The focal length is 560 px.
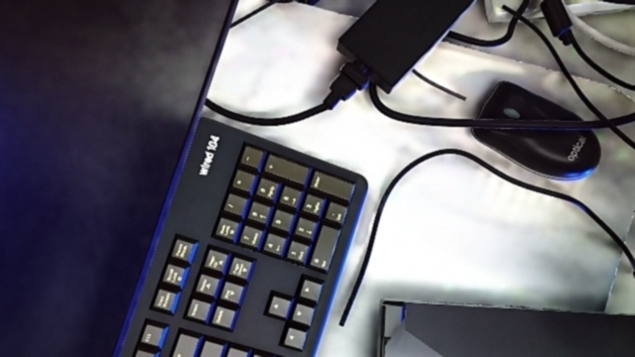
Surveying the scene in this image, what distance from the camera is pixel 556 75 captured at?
47.1 cm

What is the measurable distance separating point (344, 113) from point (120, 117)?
26.3 centimetres

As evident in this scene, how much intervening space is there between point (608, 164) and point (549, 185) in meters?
0.052

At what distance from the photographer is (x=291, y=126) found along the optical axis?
0.477 meters

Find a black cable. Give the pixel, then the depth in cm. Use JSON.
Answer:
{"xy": [544, 124], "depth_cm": 41.8}

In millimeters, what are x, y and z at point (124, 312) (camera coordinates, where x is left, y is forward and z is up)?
(108, 315, -75)

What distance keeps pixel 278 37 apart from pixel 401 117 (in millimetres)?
132

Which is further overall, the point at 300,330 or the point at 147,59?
the point at 300,330

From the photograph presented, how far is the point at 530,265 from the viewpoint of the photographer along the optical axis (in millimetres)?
452

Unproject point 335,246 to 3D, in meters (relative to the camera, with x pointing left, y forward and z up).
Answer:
(-0.015, 0.448, -0.054)

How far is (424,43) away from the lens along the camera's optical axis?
453mm

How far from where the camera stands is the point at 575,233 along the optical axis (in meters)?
0.454

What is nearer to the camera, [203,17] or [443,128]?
[203,17]

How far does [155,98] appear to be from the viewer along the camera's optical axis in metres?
0.268

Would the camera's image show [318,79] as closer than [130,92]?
No

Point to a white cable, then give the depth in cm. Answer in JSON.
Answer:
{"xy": [595, 34], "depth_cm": 48.7}

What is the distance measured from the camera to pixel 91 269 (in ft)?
0.834

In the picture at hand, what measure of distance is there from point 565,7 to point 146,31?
391mm

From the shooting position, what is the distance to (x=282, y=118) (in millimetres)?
449
